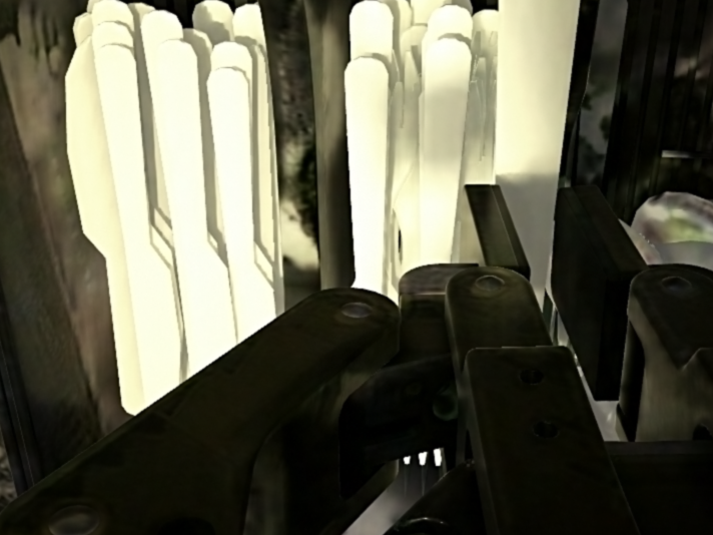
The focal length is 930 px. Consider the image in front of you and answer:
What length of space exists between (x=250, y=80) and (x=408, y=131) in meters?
0.052

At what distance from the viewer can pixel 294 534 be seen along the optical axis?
109 millimetres

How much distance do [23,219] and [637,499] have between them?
0.813ft

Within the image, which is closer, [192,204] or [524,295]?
[524,295]

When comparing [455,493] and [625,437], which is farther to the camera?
[625,437]

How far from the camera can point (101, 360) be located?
35.4 cm

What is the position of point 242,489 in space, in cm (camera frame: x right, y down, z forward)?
(-1.1, 2.1, 9.0)

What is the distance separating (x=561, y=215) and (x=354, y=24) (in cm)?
13.0

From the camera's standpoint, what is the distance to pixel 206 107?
0.302 m

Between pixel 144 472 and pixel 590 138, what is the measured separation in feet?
0.838

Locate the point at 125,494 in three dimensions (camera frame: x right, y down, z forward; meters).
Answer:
(-0.022, 0.022, 0.089)

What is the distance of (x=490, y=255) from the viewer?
0.446ft

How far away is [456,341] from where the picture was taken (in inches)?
4.47

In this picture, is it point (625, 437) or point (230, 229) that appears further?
point (230, 229)

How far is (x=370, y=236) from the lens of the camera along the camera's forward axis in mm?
291

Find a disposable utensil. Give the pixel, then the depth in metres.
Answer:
(233, 150), 0.298 metres

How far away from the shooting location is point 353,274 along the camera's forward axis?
358 mm

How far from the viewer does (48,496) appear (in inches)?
3.51
